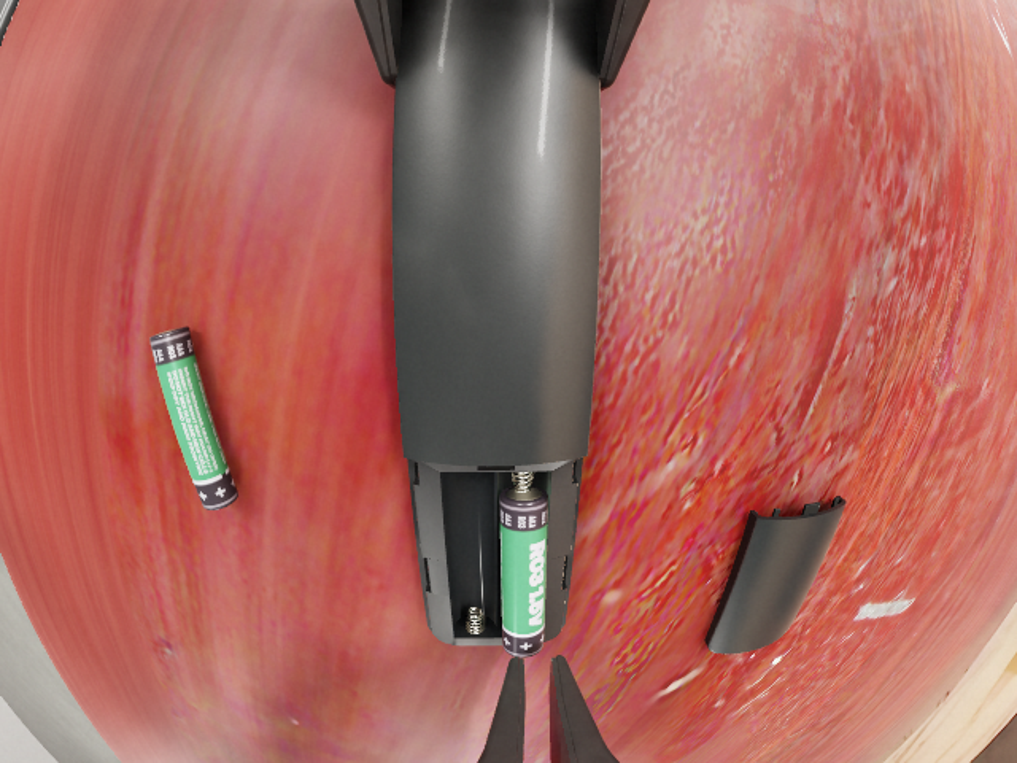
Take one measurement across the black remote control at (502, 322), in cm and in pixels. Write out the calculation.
Actual size ≈ 3.6 cm
Opposite edges: (394, 322), (597, 322)
Size in the image = 597 - 394 = 203 px
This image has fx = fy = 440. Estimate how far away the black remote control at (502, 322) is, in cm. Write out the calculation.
Depth = focal length × actual size / size in the image = 440 × 3.6 / 203 = 7.8 cm
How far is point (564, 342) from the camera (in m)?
0.076
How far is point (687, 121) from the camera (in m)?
0.077
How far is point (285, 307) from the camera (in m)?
0.084
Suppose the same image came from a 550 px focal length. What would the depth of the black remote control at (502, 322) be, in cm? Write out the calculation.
Depth = focal length × actual size / size in the image = 550 × 3.6 / 203 = 9.8 cm
